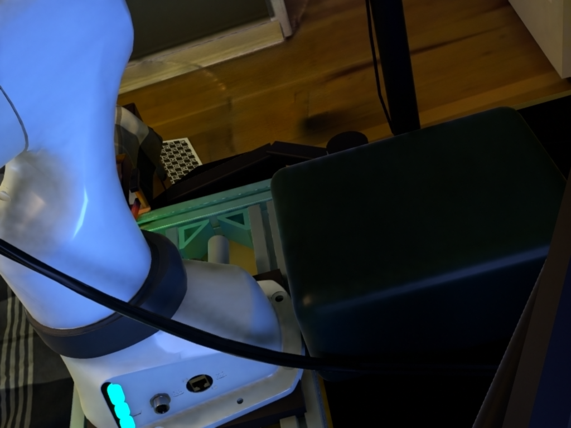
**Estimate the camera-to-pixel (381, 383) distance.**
679 mm

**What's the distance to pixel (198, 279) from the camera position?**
638 mm

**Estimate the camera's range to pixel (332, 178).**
717 mm

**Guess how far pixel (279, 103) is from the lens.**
2382 mm

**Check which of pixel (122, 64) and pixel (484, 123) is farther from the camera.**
pixel (484, 123)

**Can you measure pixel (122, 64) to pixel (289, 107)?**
1852 mm

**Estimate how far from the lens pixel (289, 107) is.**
2353 mm

